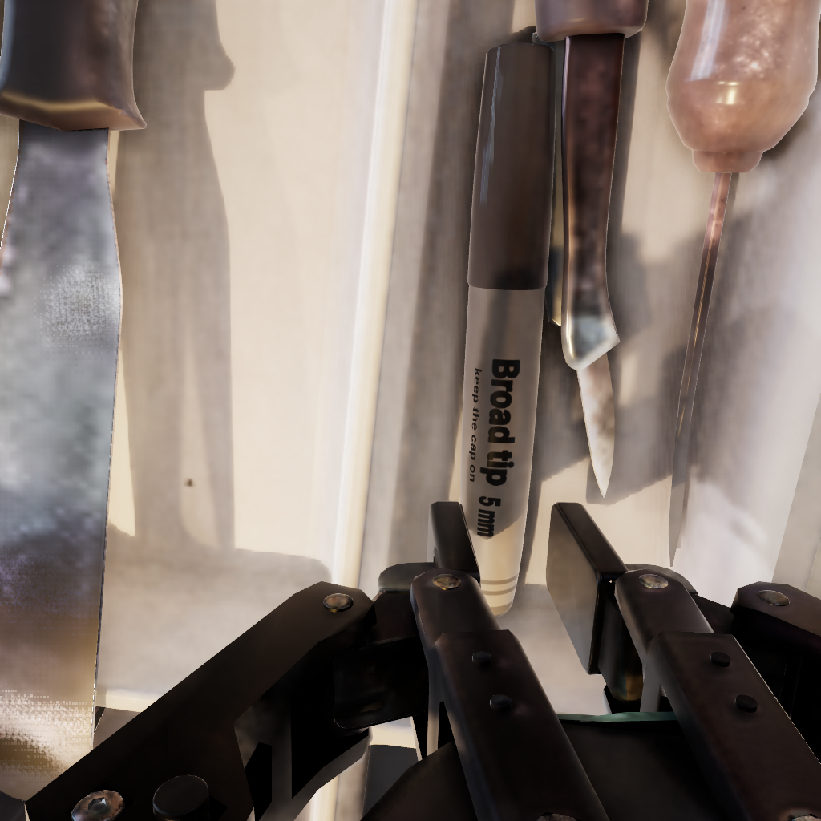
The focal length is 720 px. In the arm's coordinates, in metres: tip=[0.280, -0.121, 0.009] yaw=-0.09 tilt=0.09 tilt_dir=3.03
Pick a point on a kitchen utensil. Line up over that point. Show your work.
Kitchen utensil: at (591, 49)
Spot straight below the gripper: (498, 522)
Gap right in the picture ≈ 0.012 m
Gap up in the picture ≈ 0.110 m
Picture right, in the arm's axes = (cos(yaw), sin(yaw)) = (cos(-0.09), sin(-0.09)) = (0.996, -0.090)
Picture up, in the arm's axes = (-sin(yaw), cos(yaw)) = (0.090, 0.996)
Move = gap right × picture right + gap up × picture up = 0.012 × (0.996, -0.090) + 0.110 × (0.090, 0.996) = (0.022, 0.108) m
Goal = tip + move = (0.280, -0.121) + (0.022, 0.108) = (0.302, -0.013) m
Distance to move = √(0.022² + 0.108²) = 0.110 m
Lined up before the move (within 0.02 m)? 0.110 ≥ 0.02, so no
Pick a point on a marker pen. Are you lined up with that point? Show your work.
Marker pen: at (487, 388)
Spot straight below the gripper: (498, 522)
Gap right in the picture ≈ -0.005 m
Gap up in the picture ≈ 0.035 m
Picture right, in the arm's axes = (cos(yaw), sin(yaw)) = (cos(-0.09), sin(-0.09)) = (0.996, -0.090)
Picture up, in the arm's axes = (-sin(yaw), cos(yaw)) = (0.090, 0.996)
Move = gap right × picture right + gap up × picture up = -0.005 × (0.996, -0.090) + 0.035 × (0.090, 0.996) = (-0.002, 0.035) m
Goal = tip + move = (0.280, -0.121) + (-0.002, 0.035) = (0.278, -0.086) m
Distance to move = √((-0.002)² + 0.035²) = 0.035 m
Lined up (within 0.02 m)? 0.035 ≥ 0.02, so no
